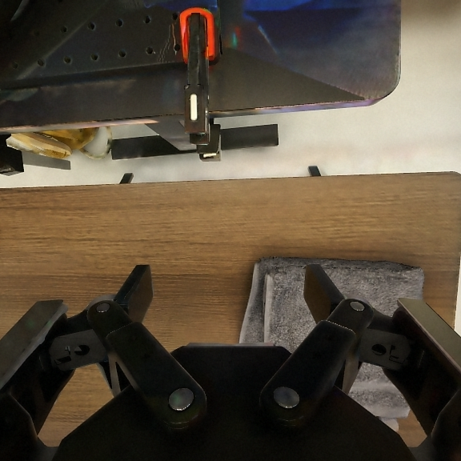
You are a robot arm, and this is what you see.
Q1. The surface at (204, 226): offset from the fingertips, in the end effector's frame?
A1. left: 23 mm, down: 23 mm, forward: 149 mm

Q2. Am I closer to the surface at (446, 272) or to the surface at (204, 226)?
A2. the surface at (204, 226)

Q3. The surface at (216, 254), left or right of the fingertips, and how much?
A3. left: 10 mm

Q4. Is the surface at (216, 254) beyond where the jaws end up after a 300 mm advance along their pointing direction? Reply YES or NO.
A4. NO

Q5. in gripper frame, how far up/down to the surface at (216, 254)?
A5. down: 54 mm

